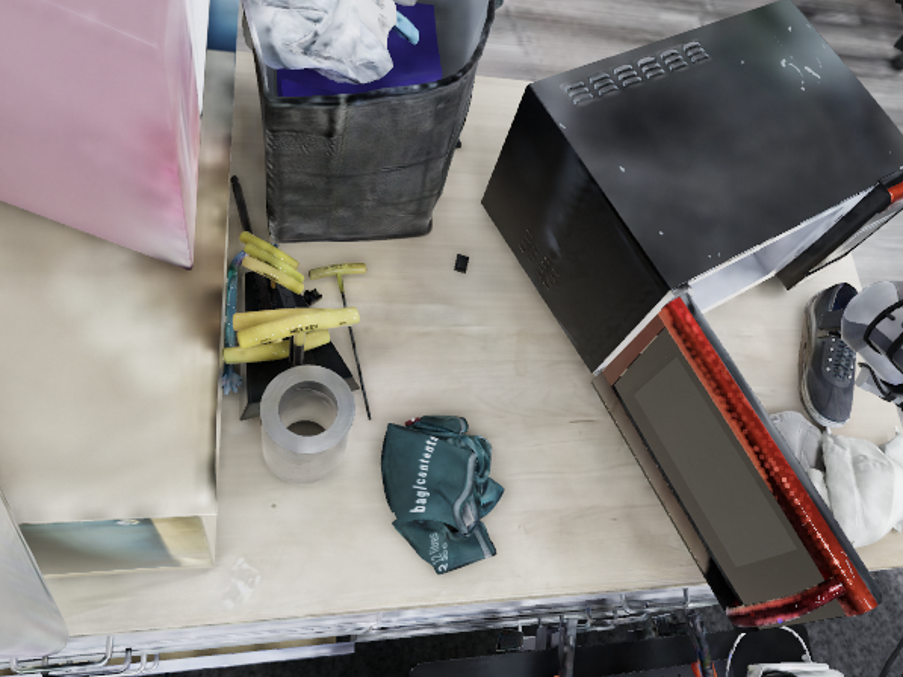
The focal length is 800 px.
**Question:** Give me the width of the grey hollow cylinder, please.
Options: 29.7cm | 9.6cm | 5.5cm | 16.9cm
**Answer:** 9.6cm

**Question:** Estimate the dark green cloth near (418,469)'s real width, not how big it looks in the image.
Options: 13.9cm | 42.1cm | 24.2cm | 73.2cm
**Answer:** 13.9cm

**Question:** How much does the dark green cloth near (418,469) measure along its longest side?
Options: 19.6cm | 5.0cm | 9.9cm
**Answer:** 19.6cm

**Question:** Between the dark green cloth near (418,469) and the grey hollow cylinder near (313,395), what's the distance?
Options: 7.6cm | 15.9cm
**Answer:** 15.9cm

